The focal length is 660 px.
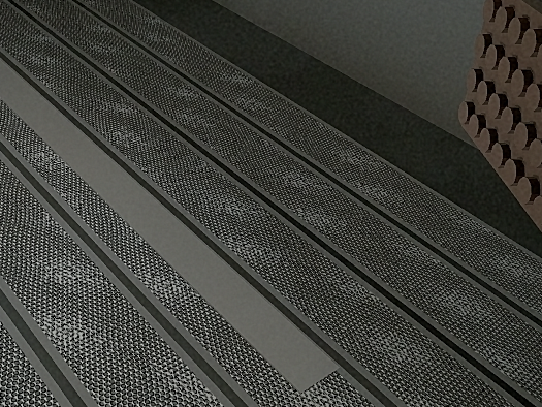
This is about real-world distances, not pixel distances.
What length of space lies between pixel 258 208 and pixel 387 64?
2.482 feet

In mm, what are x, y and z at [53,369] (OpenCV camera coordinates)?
(-327, 249, 970)

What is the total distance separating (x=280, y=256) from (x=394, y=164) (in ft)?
1.673

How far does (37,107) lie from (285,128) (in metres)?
0.617

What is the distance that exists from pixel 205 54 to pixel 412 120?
629 millimetres

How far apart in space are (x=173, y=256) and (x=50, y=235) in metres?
0.235

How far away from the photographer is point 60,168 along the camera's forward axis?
1369mm

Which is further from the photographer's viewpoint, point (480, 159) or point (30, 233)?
point (480, 159)

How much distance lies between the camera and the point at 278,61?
2.034 m

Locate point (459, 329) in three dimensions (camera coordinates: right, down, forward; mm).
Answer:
(333, 223, 1228)

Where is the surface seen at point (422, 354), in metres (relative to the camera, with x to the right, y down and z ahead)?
(0.253, 0.255, 1.157)

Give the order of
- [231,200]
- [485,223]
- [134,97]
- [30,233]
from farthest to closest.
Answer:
[134,97]
[485,223]
[231,200]
[30,233]

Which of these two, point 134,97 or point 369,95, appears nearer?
point 134,97

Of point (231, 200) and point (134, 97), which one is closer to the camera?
point (231, 200)

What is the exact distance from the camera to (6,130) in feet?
4.735

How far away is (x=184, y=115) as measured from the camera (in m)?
1.654

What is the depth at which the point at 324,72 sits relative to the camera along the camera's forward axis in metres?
2.029

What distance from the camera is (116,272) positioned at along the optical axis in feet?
3.811

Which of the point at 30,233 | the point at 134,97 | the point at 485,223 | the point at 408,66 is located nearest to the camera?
the point at 30,233

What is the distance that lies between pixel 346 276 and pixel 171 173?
44.2cm

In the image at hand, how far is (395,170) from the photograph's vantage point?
1.633 m

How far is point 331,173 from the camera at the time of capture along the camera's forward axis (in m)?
1.569

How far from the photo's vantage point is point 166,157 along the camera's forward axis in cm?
148.4
